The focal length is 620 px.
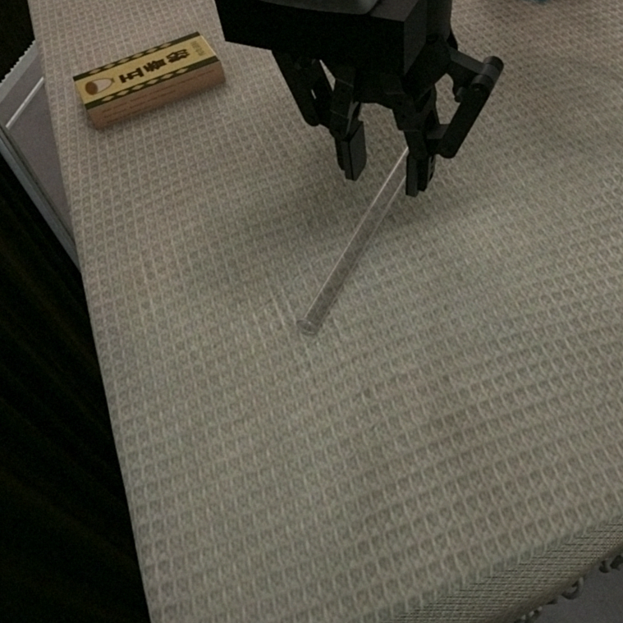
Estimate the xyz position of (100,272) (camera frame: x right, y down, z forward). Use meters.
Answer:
(-0.156, -0.028, 0.456)

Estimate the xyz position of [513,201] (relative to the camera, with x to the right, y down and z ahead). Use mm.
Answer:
(148, -81, 453)

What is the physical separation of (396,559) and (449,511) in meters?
0.04

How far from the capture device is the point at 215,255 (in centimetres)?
45.4

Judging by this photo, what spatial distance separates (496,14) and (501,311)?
1.131 feet

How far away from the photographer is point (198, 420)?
38.0 centimetres

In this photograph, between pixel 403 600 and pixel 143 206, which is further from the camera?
pixel 143 206

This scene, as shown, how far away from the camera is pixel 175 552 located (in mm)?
335

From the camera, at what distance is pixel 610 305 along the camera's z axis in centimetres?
39.4

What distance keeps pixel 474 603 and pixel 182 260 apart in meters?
0.30

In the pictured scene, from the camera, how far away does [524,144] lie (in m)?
0.49

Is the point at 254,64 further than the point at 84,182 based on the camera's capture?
Yes

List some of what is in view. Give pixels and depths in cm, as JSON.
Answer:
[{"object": "clear thin tube", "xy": [334, 279], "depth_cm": 41.3}]

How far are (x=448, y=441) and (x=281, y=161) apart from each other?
269 mm

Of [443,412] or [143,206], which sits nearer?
[443,412]

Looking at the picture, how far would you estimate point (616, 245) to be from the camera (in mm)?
420

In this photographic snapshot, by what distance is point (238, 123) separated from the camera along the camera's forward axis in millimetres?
538

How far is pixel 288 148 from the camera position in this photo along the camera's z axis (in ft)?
1.68
